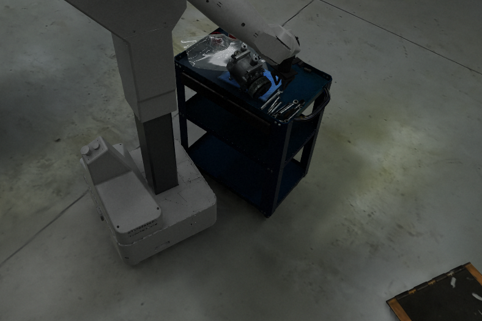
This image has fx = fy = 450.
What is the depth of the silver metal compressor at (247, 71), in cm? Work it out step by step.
Actual size ≈ 20.9 cm
Edge pixels: (231, 56), (267, 90)
Size in the image = √((267 − 231)² + (90 − 56)²) = 50 px
Distance = focal length × actual size ÷ size in the image = 450 × 20.9 ÷ 50 = 188.1 cm
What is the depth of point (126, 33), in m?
1.437
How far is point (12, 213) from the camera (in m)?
2.313
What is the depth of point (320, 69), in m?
3.339
